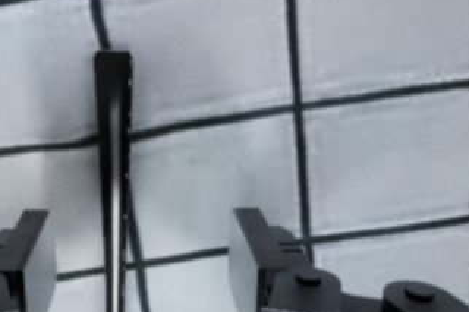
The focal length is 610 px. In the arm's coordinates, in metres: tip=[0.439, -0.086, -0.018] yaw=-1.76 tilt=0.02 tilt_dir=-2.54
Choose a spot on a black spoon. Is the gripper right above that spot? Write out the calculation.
Black spoon: pixel (113, 179)
Spot straight below the gripper: (141, 226)
Offset right in the picture ≈ -0.008 m
Offset up in the picture ≈ 0.015 m
Picture right, in the arm's axes = (cos(yaw), sin(yaw)) = (cos(-1.76), sin(-1.76)) = (-0.188, -0.982)
Picture up, in the arm's axes = (-sin(yaw), cos(yaw)) = (0.982, -0.188)
Move = offset right · picture right + offset up · picture up = -0.008 · (-0.188, -0.982) + 0.015 · (0.982, -0.188) = (0.016, 0.005) m
Target = tip + move = (0.439, -0.086) + (0.016, 0.005) = (0.455, -0.081) m
Distance to move = √(0.016² + 0.005²) = 0.017 m
Lined up (within 0.02 m)? 0.017 < 0.02, so yes
